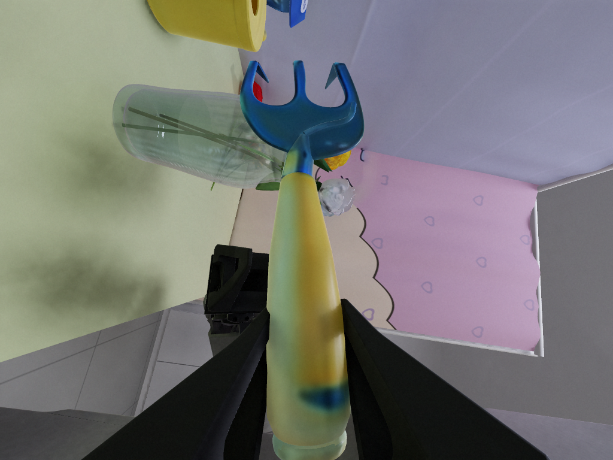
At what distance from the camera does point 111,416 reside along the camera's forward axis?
0.252 meters

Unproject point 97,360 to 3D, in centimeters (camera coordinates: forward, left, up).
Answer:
(123.4, 118.0, -73.8)

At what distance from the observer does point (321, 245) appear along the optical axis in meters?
0.102

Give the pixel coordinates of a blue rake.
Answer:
(311, 366)

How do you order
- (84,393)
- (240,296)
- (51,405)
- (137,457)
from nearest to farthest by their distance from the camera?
1. (137,457)
2. (240,296)
3. (51,405)
4. (84,393)

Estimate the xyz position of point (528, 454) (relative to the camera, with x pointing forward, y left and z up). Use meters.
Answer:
(0.034, -0.034, -0.035)

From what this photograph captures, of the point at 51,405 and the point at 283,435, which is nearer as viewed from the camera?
the point at 283,435

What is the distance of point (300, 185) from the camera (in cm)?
11.6

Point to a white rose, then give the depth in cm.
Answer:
(340,201), 23.0 cm

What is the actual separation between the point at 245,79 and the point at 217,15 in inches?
6.96

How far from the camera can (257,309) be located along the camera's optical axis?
9.12 inches

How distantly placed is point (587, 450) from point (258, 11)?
2.059ft

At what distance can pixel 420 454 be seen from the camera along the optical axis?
0.117 ft

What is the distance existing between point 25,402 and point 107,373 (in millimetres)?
471

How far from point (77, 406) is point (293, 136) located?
1864 mm

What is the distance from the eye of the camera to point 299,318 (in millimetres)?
86

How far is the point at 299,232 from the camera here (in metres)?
0.102

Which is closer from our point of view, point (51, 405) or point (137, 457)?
point (137, 457)

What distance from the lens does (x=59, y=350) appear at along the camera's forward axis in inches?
39.40
